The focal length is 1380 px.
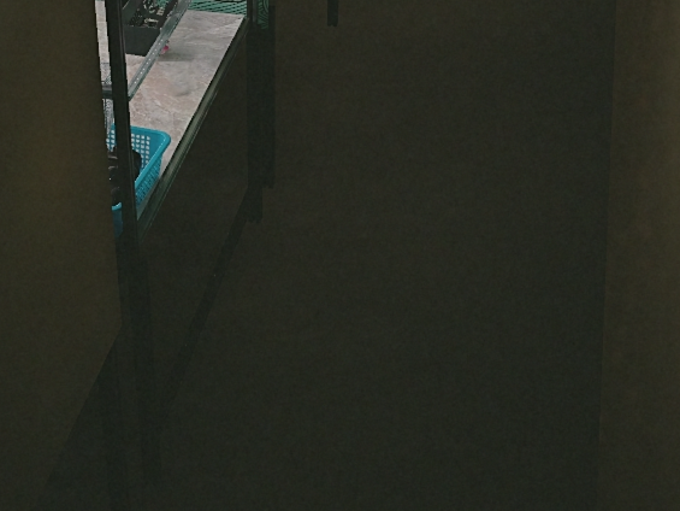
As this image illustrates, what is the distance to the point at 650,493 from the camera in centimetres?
242.5

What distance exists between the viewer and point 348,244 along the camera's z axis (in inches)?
174.63

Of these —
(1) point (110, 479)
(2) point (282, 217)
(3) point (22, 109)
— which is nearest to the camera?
(3) point (22, 109)

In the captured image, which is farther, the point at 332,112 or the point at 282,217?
the point at 332,112

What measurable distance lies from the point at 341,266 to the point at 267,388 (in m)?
0.60

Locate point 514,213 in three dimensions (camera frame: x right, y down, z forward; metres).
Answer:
(0.577, -0.138, 4.595)

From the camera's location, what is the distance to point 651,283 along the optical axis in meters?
2.86

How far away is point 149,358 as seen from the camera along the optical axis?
3318 mm

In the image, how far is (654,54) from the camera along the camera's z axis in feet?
11.57

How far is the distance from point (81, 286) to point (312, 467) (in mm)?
1160

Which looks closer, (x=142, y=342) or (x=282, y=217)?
(x=142, y=342)

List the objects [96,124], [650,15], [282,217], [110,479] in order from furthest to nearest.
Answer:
[282,217], [650,15], [110,479], [96,124]

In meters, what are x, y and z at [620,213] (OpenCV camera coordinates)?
(0.810, -0.121, 4.026)

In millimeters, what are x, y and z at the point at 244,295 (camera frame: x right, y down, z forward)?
(-290, 123, 4210)

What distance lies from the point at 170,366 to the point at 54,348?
4.484ft

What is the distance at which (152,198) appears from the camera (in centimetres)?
331.8

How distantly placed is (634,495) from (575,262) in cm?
178.1

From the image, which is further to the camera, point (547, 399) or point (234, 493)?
point (547, 399)

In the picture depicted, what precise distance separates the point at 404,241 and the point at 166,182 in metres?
1.27

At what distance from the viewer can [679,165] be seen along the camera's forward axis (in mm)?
2612

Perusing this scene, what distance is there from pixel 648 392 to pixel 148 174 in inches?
48.69

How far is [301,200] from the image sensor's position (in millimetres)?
4622

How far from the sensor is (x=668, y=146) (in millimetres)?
2863
